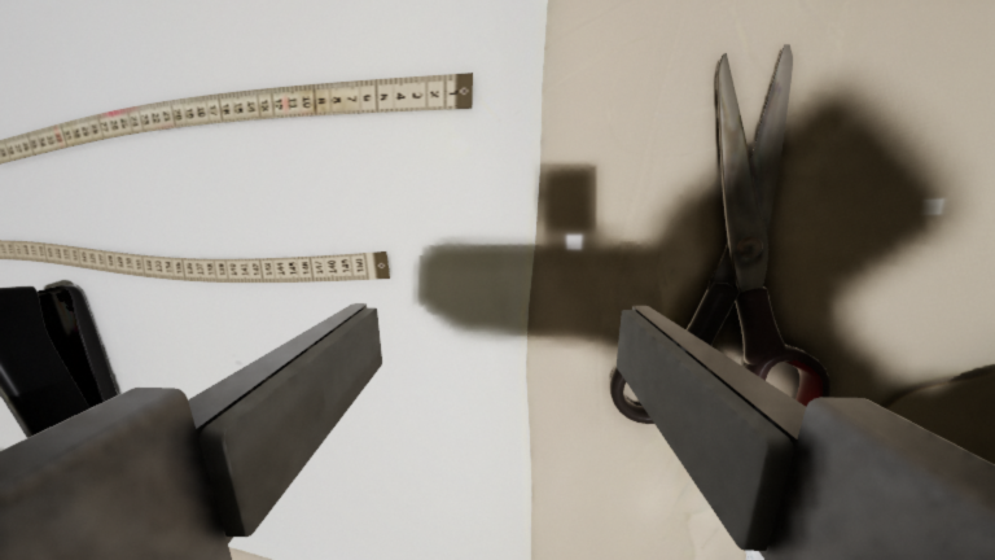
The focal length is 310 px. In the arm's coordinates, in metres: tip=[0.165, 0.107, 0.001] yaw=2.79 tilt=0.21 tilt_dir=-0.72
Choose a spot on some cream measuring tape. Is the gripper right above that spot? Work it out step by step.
Cream measuring tape: pixel (377, 91)
Going straight down, the gripper lands at: (533, 282)
Gap right in the image: about -0.088 m
Gap up in the image: about 0.103 m
Image right, in the arm's axes = (cos(yaw), sin(yaw)) = (cos(2.79), sin(2.79)) = (-0.939, 0.344)
Image up, in the arm's axes = (-sin(yaw), cos(yaw)) = (-0.344, -0.939)
Move = gap right * image right + gap up * image up = -0.088 * (-0.939, 0.344) + 0.103 * (-0.344, -0.939) = (0.047, -0.127) m
Target = tip + move = (0.165, 0.107) + (0.047, -0.127) = (0.212, -0.020) m
Length of the move = sqrt(0.047^2 + (-0.127)^2) = 0.135 m
Lined up (within 0.02 m)? 0.135 >= 0.02, so no
